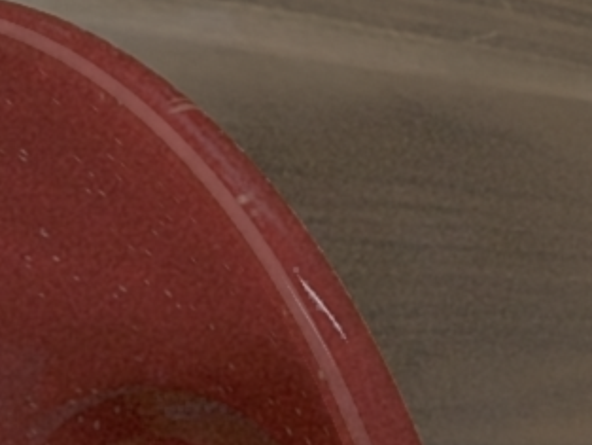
- How far is pixel x=33, y=372 from me, looking through this camera?
- About 162 mm
- When you look at this picture and think about how far things are from the camera, which would you say is nearer, pixel x=55, y=23 or pixel x=301, y=250?
- Pixel x=301, y=250
- Calculate the distance from pixel x=55, y=23 to pixel x=290, y=319.
- About 40 mm
- I want the one farther from the camera, pixel x=290, y=319 or pixel x=146, y=29.
- Pixel x=146, y=29
- closest to cam between pixel x=432, y=290 and pixel x=50, y=19?
- Pixel x=50, y=19
- Q: distance between pixel x=432, y=290 and pixel x=33, y=372?
- About 158 mm
- If you measured straight from pixel x=50, y=19 to pixel x=146, y=29 with a ruler, what would you get?
- About 190 mm
